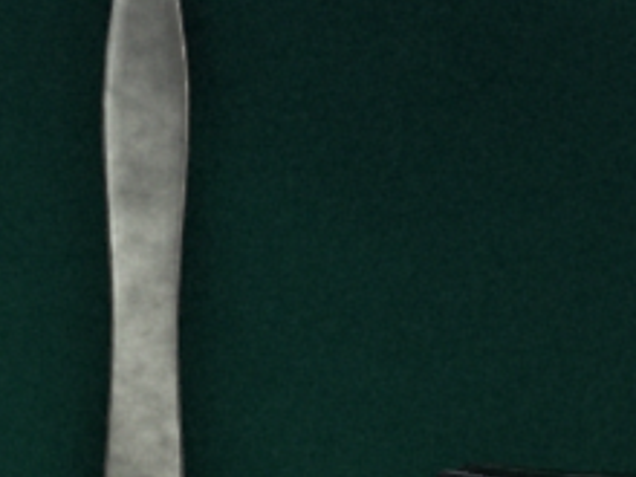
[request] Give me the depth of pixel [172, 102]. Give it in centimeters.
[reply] 11.2 centimeters
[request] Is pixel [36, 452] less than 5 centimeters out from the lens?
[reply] no
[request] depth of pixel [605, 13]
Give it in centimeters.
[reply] 11.9 centimeters
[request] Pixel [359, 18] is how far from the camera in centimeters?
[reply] 11.6 centimeters
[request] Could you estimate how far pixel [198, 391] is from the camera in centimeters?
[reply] 12.8 centimeters
